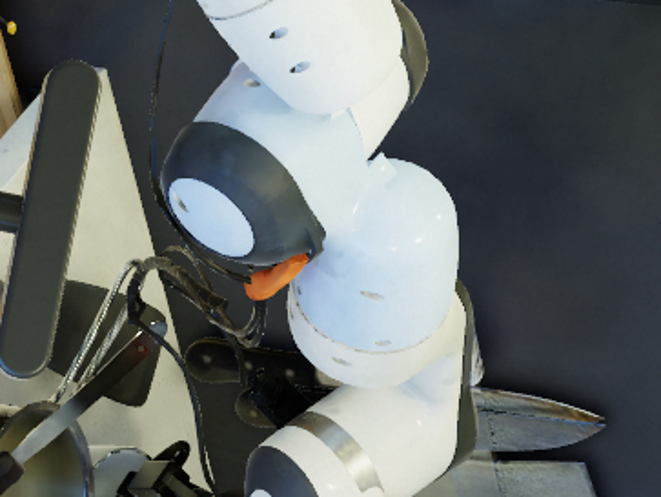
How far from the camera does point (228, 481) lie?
4555 mm

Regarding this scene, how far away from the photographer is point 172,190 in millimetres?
3712

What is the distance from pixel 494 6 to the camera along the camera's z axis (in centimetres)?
411.5

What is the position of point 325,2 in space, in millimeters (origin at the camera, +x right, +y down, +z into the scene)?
(-4, -158, 3611)

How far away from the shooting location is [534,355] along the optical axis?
4.31 m

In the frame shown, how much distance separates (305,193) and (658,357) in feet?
2.04

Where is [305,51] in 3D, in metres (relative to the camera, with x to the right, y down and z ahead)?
(-0.016, -0.127, 3.621)

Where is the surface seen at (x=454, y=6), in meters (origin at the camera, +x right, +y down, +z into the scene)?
(0.091, -0.178, 4.133)

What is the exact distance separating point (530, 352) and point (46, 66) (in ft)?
1.44

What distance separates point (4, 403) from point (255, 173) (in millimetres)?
638

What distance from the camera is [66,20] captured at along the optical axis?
14.192 feet

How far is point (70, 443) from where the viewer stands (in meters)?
4.16

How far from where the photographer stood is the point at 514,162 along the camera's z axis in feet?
13.78

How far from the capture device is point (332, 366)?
384.4cm

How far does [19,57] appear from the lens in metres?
4.37

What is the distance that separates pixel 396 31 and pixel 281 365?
2.634 feet
